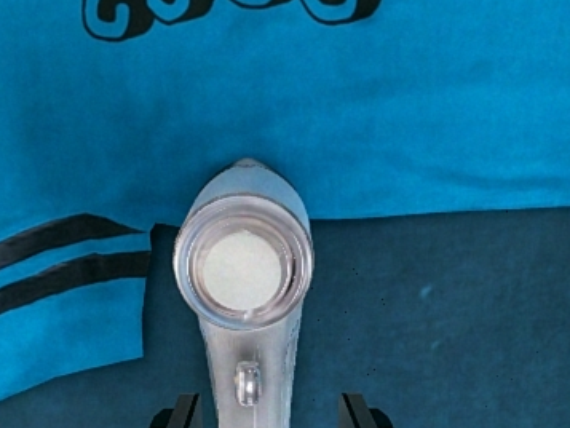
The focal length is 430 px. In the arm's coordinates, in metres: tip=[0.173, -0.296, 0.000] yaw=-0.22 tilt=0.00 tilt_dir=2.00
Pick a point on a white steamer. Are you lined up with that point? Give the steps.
White steamer: pixel (241, 395)
Spot straight below the gripper: (268, 360)
Offset right in the image ≈ -0.012 m
Offset up in the image ≈ -0.012 m
Image right, in the arm's axes = (cos(yaw), sin(yaw)) = (cos(-0.22), sin(-0.22)) = (0.976, -0.218)
Image up, in the arm's axes = (-sin(yaw), cos(yaw)) = (0.218, 0.976)
Move = offset right × image right + offset up × image up = -0.012 × (0.976, -0.218) + (-0.012) × (0.218, 0.976) = (-0.014, -0.009) m
New position = tip + move = (0.173, -0.296) + (-0.014, -0.009) = (0.159, -0.305) m
Distance to move = √((-0.014)² + (-0.009)²) = 0.017 m
Lined up (within 0.02 m)? 0.017 < 0.02, so yes
